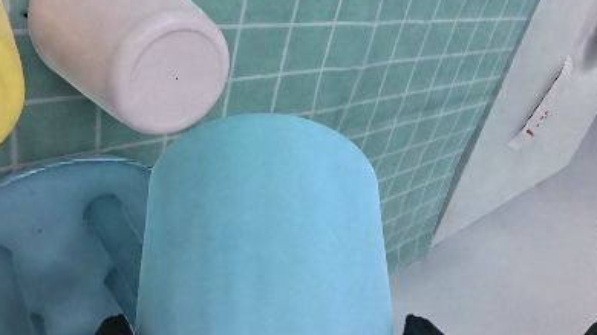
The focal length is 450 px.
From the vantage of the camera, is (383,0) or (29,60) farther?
(383,0)

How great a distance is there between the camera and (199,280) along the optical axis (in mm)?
100

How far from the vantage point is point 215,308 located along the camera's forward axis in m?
0.095

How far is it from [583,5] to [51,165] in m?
0.769

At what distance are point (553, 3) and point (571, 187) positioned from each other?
72.5cm

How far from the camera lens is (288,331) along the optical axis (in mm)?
93

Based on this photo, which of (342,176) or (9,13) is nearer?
(342,176)

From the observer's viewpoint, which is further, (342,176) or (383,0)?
(383,0)

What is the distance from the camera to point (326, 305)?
0.099 m

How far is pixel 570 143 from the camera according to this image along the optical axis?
111.4 cm

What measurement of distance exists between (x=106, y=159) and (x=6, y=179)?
5.5 cm

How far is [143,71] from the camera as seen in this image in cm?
16.8

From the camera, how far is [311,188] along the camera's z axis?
4.58 inches

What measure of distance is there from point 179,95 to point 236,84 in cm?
13.5

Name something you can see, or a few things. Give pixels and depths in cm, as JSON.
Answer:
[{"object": "pink cup", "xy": [158, 74], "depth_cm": 17.4}]

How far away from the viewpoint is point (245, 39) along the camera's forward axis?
0.301 m

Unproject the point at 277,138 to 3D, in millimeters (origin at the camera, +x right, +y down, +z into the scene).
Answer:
(-7, -8, 124)

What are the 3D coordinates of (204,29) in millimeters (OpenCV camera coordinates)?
(-39, -56, 176)
